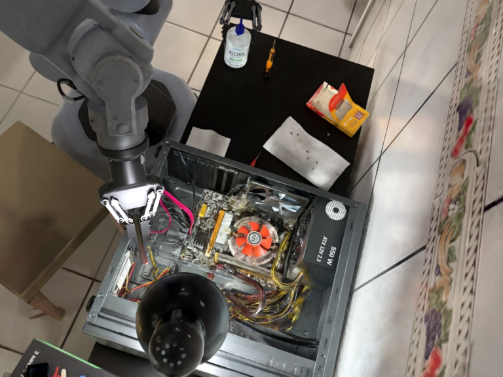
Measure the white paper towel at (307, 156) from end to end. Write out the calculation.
Actual size ≈ 19.1 cm
Opposite edges: (275, 131), (336, 179)
Size in pixels = √((336 − 275)² + (179 − 131)²) = 78 px
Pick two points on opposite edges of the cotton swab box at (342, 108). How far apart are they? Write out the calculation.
Actual size ≈ 14.8 cm
Opposite edges: (317, 89), (362, 123)
Size in pixels = √((362 − 317)² + (123 − 89)²) = 56 px
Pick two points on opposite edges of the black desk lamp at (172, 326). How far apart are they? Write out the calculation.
Actual size ≈ 11.7 cm
Opposite edges: (140, 345), (225, 297)
Size in pixels = √((225 − 140)² + (345 − 297)²) = 98 px
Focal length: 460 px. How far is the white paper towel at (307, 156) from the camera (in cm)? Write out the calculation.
Depth = focal length × actual size / size in pixels = 460 × 19.1 / 78 = 112.6 cm
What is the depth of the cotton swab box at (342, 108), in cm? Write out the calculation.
Depth = focal length × actual size / size in pixels = 460 × 14.8 / 56 = 121.6 cm
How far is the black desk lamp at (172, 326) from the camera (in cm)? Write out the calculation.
Depth = focal length × actual size / size in pixels = 460 × 11.7 / 98 = 54.9 cm
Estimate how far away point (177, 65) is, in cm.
212.6
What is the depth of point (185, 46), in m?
2.17
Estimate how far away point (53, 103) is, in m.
1.96
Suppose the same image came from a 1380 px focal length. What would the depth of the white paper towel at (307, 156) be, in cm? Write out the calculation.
Depth = focal length × actual size / size in pixels = 1380 × 19.1 / 78 = 337.9 cm
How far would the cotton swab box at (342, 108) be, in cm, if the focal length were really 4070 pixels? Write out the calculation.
Depth = focal length × actual size / size in pixels = 4070 × 14.8 / 56 = 1075.6 cm
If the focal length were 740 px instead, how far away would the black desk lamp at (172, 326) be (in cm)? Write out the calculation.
Depth = focal length × actual size / size in pixels = 740 × 11.7 / 98 = 88.3 cm
